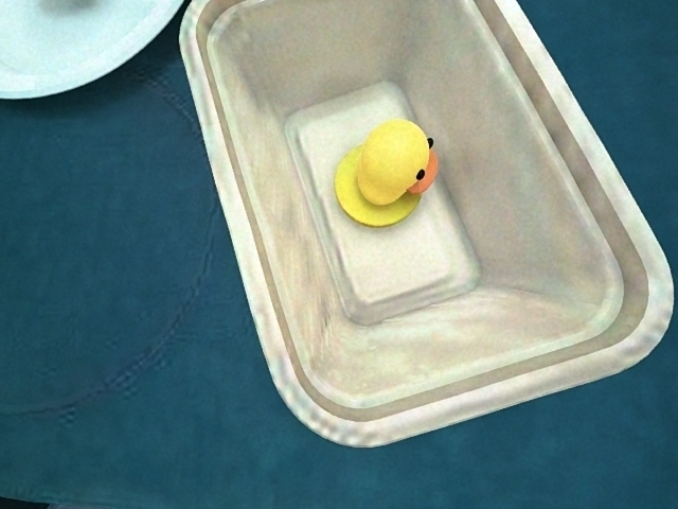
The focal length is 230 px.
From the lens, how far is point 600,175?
72 mm

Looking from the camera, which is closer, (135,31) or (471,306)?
(471,306)

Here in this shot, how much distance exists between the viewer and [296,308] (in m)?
0.080

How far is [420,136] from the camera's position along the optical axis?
0.294 ft

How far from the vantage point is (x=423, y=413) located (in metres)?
0.065

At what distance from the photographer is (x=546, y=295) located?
0.292ft

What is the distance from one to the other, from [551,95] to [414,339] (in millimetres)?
100

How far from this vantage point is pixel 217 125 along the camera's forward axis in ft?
0.273

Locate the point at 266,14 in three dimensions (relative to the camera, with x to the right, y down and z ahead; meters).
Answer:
(-0.032, -0.107, 0.101)

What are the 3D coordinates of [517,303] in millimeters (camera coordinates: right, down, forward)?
(75, 21, 95)

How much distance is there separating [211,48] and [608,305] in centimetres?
17.6

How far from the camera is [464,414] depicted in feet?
0.211

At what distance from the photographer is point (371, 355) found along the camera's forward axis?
93 millimetres

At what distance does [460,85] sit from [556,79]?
3.7 centimetres

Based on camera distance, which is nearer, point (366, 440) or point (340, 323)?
point (366, 440)

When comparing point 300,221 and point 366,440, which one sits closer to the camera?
point 366,440

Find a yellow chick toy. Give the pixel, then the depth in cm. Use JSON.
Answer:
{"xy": [404, 148], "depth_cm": 8.8}

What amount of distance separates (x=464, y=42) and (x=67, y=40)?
260 millimetres
